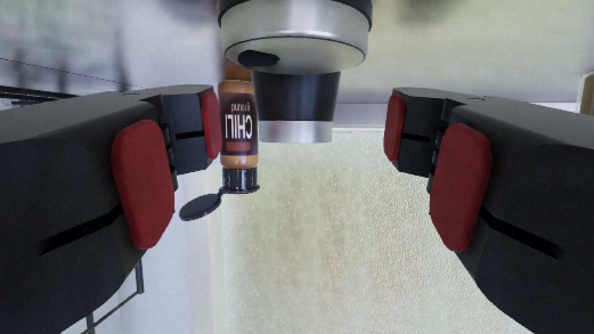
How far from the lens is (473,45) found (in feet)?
0.451

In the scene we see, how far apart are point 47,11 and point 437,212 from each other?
165mm

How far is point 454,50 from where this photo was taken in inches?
5.82

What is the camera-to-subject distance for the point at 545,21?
0.106m

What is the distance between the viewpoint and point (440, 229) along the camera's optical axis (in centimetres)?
8.1

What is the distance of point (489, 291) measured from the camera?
62mm

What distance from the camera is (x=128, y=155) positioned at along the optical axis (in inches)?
2.55

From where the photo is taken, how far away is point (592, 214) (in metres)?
0.044

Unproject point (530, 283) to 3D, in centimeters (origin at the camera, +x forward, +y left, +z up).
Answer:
(5.4, -5.0, -2.5)

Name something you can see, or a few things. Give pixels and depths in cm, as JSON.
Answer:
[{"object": "silver lid", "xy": [266, 30], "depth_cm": 8.0}]

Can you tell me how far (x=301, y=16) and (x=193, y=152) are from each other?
0.271ft

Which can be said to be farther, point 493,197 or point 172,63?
point 172,63

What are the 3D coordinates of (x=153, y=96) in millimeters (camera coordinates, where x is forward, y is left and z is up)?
(100, 53, 26)

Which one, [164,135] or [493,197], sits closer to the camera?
[493,197]

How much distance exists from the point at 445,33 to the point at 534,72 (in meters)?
0.137

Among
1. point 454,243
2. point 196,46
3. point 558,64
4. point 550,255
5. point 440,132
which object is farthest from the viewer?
point 558,64

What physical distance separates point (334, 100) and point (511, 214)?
0.415 feet

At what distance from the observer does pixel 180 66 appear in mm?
200
